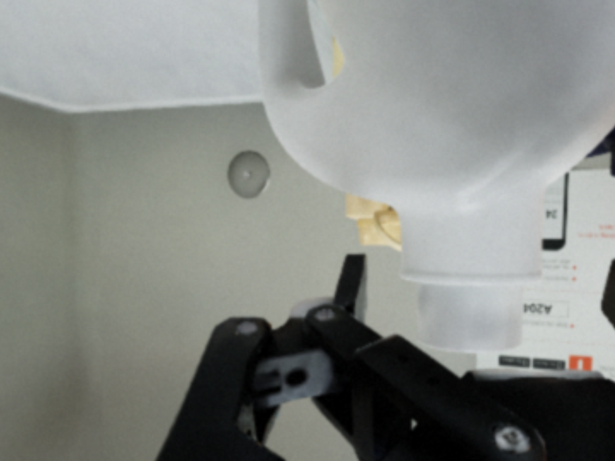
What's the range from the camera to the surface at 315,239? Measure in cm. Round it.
Approximately 99 centimeters.

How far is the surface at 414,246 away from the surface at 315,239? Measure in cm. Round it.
Approximately 82 centimeters.

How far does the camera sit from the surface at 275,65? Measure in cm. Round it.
Approximately 22 centimeters.

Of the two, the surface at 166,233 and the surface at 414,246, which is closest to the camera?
The surface at 414,246.

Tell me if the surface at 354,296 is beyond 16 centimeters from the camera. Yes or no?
No.

